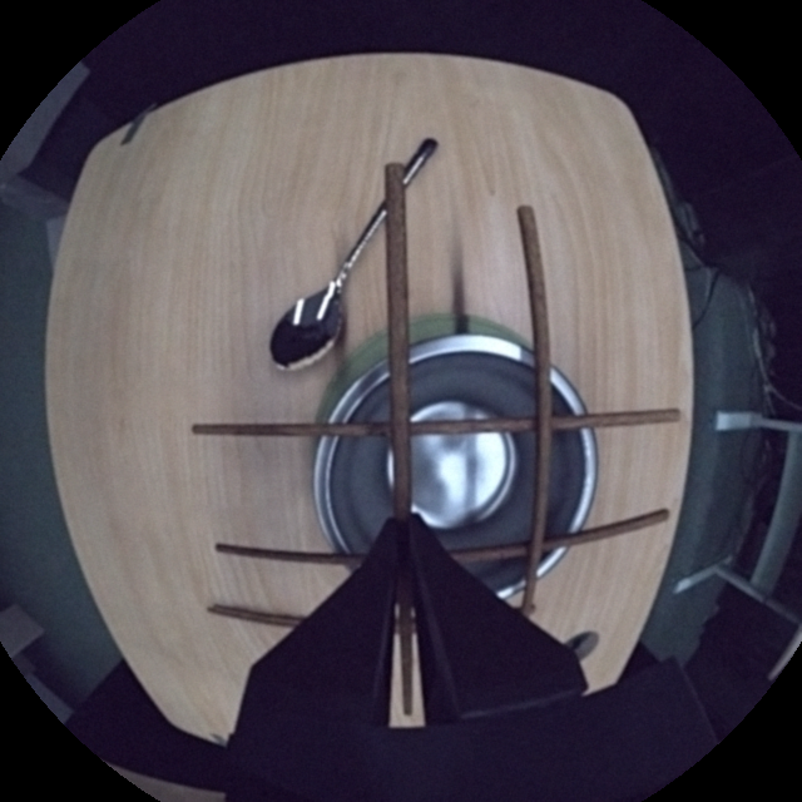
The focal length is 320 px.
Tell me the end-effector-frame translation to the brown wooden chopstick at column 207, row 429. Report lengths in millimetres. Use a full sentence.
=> From the current fingertip position, the brown wooden chopstick at column 207, row 429 is reached by moving 89 mm left, 21 mm up and 33 mm forward.
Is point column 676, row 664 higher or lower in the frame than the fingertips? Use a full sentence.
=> Point column 676, row 664 is lower in the frame.
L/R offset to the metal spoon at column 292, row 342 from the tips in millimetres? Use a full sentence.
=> The lateral move that lines the hand up with the metal spoon at column 292, row 342 is 61 mm left.
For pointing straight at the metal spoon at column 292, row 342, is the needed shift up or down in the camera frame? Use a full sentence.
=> To be aimed dead at the metal spoon at column 292, row 342, I should move in my camera view up.
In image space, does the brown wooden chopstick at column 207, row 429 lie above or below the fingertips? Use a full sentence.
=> In the image, the brown wooden chopstick at column 207, row 429 is above the fingertips.
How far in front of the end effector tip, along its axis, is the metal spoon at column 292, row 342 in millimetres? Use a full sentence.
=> Depth-wise, along the approach, the metal spoon at column 292, row 342 lies in front of the fingers by 93 mm.
